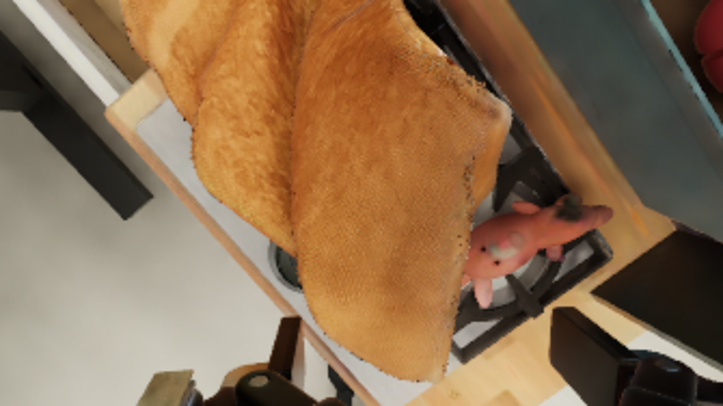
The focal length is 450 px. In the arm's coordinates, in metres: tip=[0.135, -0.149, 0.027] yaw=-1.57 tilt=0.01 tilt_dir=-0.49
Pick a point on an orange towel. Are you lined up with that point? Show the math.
Orange towel: at (322, 130)
Going straight down, the gripper lands at: (409, 295)
Gap right in the image ≈ -0.034 m
Gap up in the image ≈ 0.071 m
Image right, in the arm's axes = (cos(yaw), sin(yaw)) = (cos(-1.57), sin(-1.57)) = (0.001, -1.000)
Image up, in the arm's axes = (-sin(yaw), cos(yaw)) = (1.000, 0.001)
Move = gap right · image right + gap up · image up = -0.034 · (0.001, -1.000) + 0.071 · (1.000, 0.001) = (0.071, 0.034) m
Target = tip + move = (0.135, -0.149) + (0.071, 0.034) = (0.206, -0.115) m
Length of the move = √(0.071² + 0.034²) = 0.079 m
Lined up (within 0.02 m)? 0.079 ≥ 0.02, so no
